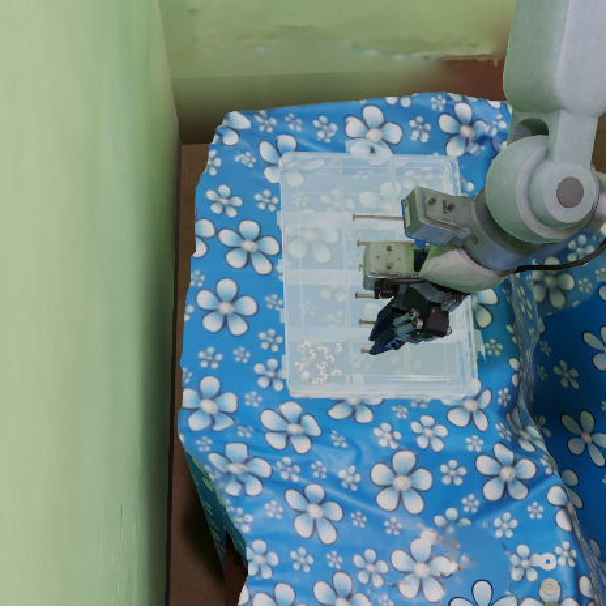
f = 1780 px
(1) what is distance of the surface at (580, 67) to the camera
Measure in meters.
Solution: 1.51 m
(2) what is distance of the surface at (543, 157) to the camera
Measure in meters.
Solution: 1.53 m
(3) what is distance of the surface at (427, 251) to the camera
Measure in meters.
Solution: 1.67 m
